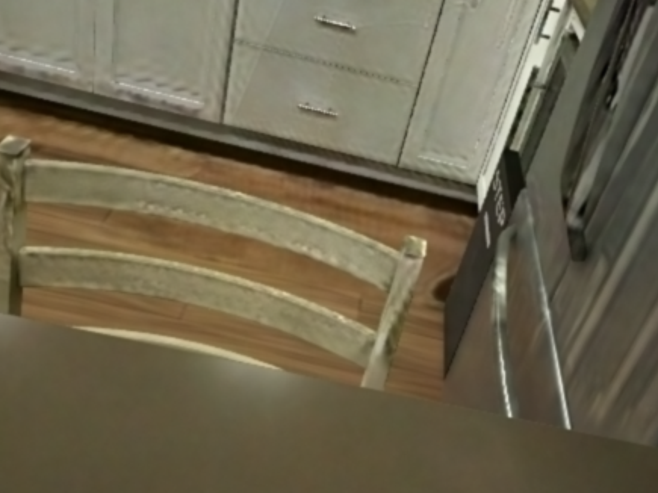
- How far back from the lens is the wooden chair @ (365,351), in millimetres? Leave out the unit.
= 799
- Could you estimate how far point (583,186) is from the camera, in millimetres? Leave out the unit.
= 991
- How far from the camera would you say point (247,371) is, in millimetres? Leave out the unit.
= 614
